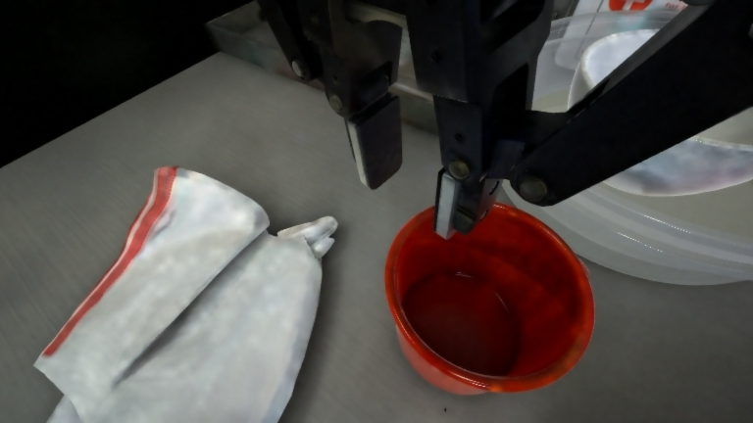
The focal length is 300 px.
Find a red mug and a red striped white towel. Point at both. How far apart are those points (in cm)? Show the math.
Red mug: pixel (533, 323), depth ~ 17.2 cm
Red striped white towel: pixel (222, 318), depth ~ 19.1 cm
Offset in the image plane ~ 18.9 cm
Depth offset = 19.1 - 17.2 = 1.9 cm
Straight-line distance = sqrt(offset in the image plane**2 + depth offset**2) = sqrt(18.9**2 + 1.9**2) = 19.0 cm
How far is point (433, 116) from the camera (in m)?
0.297
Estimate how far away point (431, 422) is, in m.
0.171
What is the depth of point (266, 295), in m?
0.198
